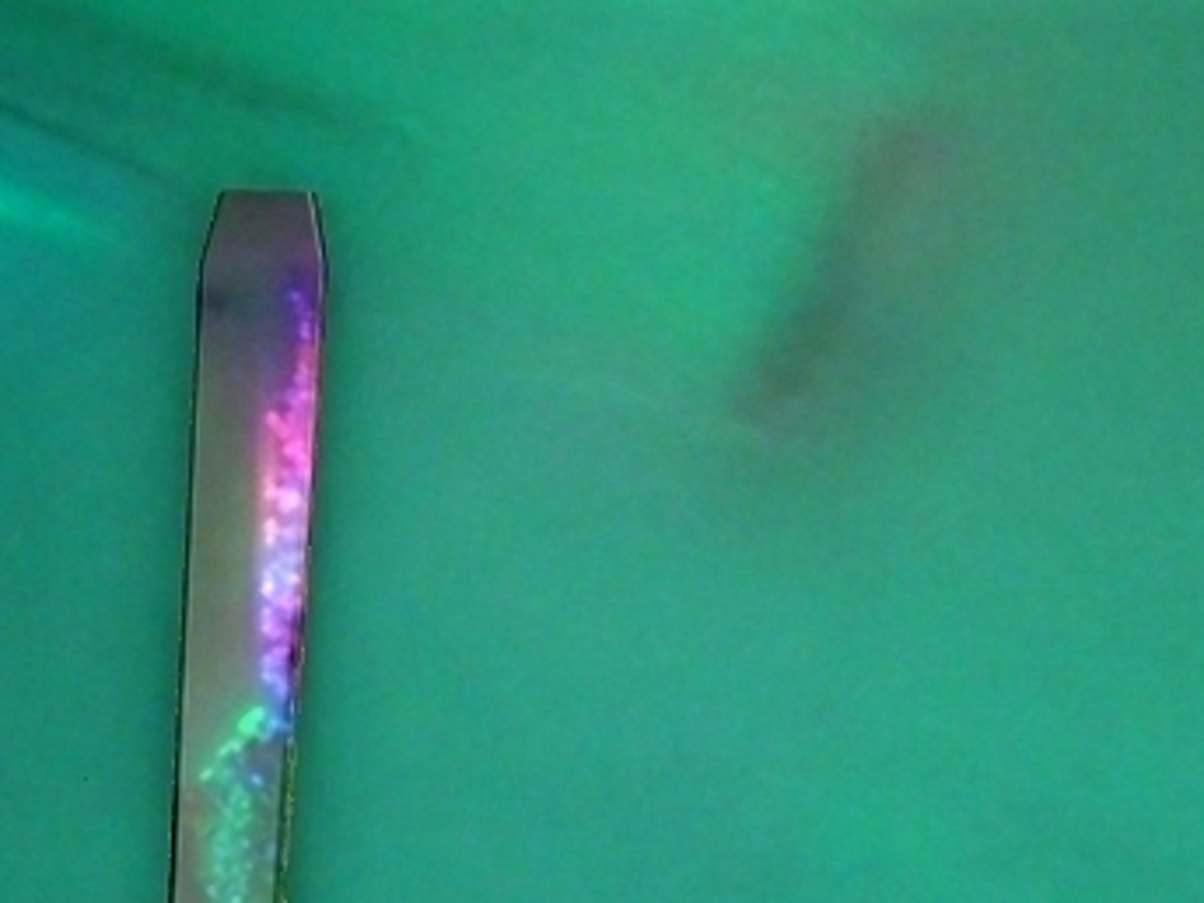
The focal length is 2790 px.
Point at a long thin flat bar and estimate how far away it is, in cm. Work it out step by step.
Pixel: (250, 246)
Edge pixels: (172, 847), (286, 853)
Span in pixels = √((286 - 172)² + (853 - 847)²) = 114 px
Actual span ≈ 1.1 cm
Distance from the camera = focal length × actual span / span in pixels = 2790 × 1.1 / 114 = 26.9 cm
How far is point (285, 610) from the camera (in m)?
0.27
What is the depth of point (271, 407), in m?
0.28
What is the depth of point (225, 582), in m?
0.27
